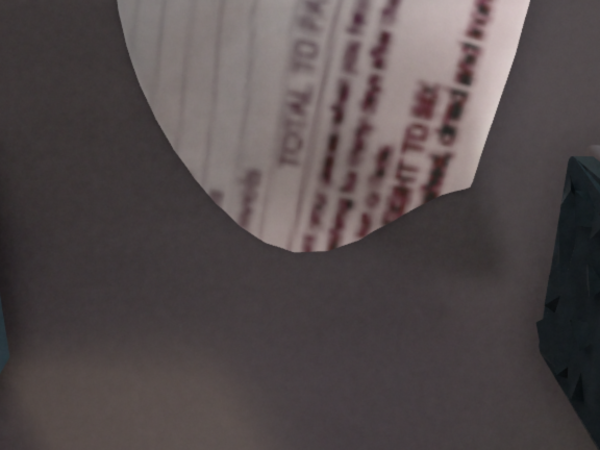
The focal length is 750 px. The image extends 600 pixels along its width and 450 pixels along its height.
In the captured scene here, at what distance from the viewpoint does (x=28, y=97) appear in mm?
86

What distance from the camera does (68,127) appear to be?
0.086 metres

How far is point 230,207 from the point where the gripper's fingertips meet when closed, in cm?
1.2

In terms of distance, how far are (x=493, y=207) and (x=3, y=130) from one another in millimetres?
59

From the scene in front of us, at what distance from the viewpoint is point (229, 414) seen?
0.283 feet

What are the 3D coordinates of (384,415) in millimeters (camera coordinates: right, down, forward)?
(10, 22, 89)

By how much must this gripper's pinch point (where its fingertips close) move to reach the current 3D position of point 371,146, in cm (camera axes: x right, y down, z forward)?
(1.1, -1.2, 1.1)

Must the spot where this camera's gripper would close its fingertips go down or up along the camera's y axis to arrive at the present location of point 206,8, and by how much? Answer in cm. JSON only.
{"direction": "up", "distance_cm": 2.7}

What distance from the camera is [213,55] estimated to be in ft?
0.278

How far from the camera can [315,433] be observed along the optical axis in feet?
0.287

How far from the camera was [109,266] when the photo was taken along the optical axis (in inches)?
3.34

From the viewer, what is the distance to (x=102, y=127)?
86mm

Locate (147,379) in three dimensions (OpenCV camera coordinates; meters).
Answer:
(-0.017, 0.017, 0.085)

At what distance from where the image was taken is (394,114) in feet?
0.290

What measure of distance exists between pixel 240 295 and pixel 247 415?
0.54 inches

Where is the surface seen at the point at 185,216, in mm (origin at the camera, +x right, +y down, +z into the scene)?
(-13, -1, 86)

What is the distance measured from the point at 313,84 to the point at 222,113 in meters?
0.011

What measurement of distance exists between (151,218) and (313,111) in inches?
0.87

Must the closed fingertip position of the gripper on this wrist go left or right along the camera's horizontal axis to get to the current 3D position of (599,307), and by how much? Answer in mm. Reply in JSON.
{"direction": "right", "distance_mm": 29}

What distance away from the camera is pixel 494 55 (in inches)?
3.59
